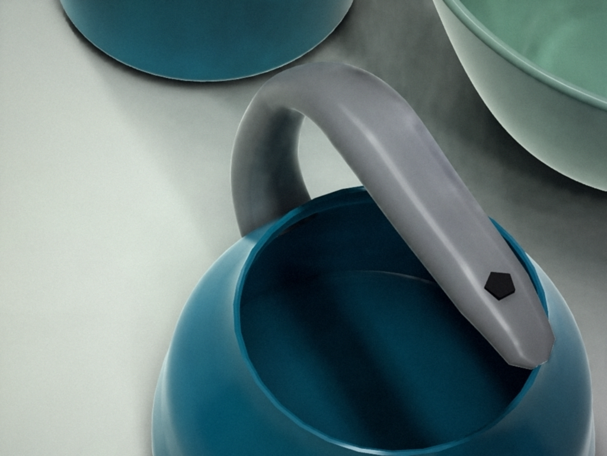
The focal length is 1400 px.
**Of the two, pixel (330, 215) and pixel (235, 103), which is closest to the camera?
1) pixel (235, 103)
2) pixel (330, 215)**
2

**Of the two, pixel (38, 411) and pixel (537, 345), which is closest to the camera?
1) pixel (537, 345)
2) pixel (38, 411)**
1

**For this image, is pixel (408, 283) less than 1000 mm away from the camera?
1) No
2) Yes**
2

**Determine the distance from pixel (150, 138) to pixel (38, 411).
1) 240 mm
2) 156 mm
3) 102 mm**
3

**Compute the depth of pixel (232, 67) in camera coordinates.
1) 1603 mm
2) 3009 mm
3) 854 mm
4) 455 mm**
4

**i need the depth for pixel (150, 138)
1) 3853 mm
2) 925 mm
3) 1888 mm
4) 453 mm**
4

